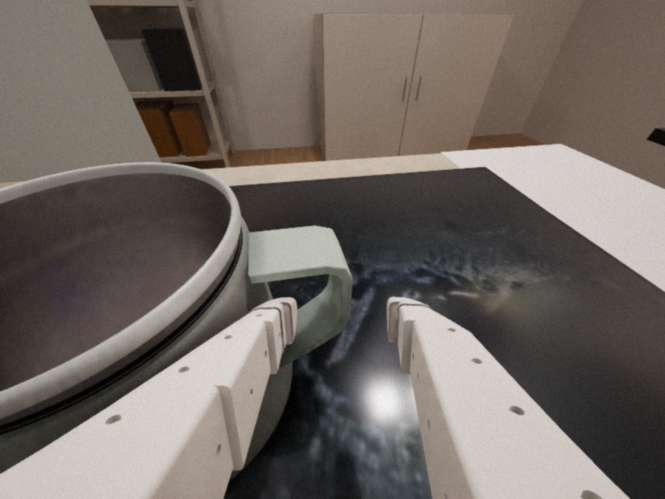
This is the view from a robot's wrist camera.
The spot at (434, 281) appears at a camera distance of 18.0 cm.
From the viewpoint of this photo, the spot at (658, 417) is 11.9 cm away.
Of the spot at (25, 159) and the spot at (16, 325), the camera is closer to the spot at (16, 325).
Comparing how far the spot at (235, 320) and the spot at (202, 405) are from the camera, the farther is the spot at (235, 320).
The camera's distance to the spot at (112, 320) comes out to 11.9 cm.
Measured in 3D, the distance from the spot at (434, 281) to the spot at (112, 320) is 18.5 cm.
A string stretched from the spot at (25, 159) to the spot at (235, 320) would measure 54.9 cm.
